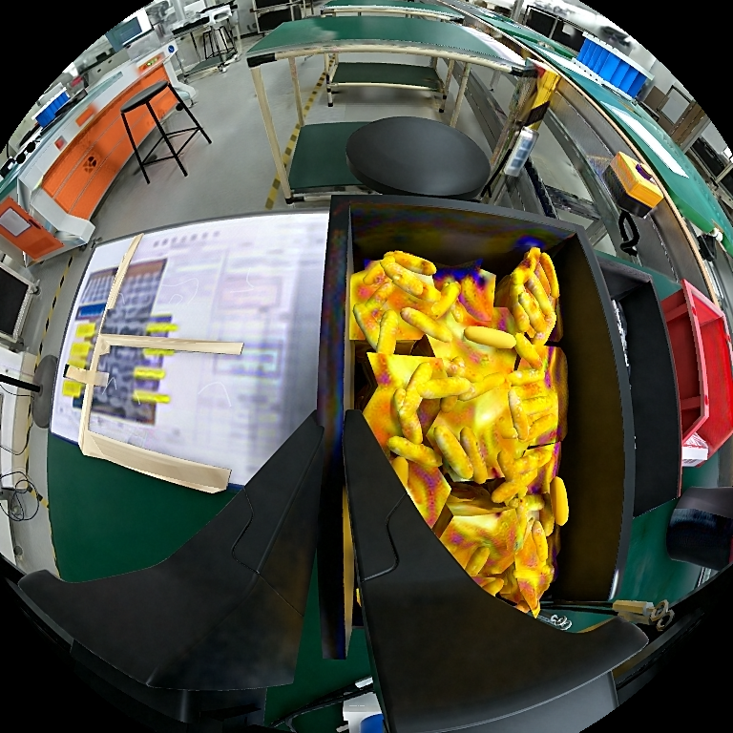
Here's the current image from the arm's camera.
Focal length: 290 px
please estimate depth for the work instruction sheet seen at x=266, y=402
A rough figure will do.
=> approximately 18 centimetres
How far is it from point x=583, y=306 over to the work instruction sheet seen at x=266, y=402? A rough figure will do.
=> approximately 18 centimetres
How much distance separates the camera from point x=441, y=419? A rough figure will do.
=> approximately 9 centimetres
So how far is point x=261, y=55 from point x=561, y=248? A rough figure will do.
=> approximately 89 centimetres
what is distance of point x=561, y=248 to the camera
A rough figure will do.
=> approximately 10 centimetres
Which one's nearer, point x=62, y=396 or point x=583, y=306?
=> point x=583, y=306
100 centimetres: is point x=373, y=164 farther than that from the camera?
=> nope
From the camera's point of view, is point x=343, y=137 or point x=261, y=55 farther away?
=> point x=343, y=137
